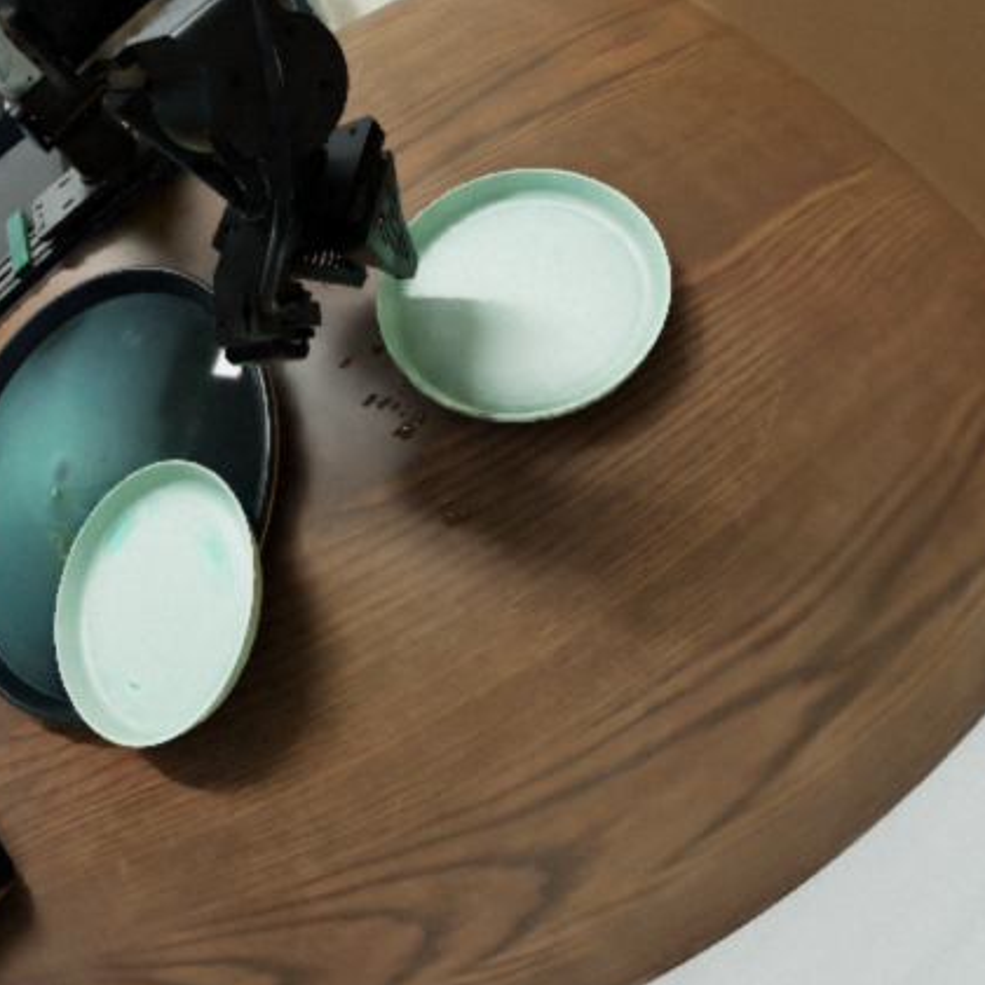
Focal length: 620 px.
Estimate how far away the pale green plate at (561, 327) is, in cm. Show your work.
Physical span ≈ 18.6 cm
Edges: (378, 293), (670, 293)
Span in the image = 670 - 378 = 292 px
Depth = focal length · physical span / span in the image = 620 · 18.6 / 292 = 39.5 cm
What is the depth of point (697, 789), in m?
0.290
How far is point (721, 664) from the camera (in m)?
0.310
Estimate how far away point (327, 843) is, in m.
0.315
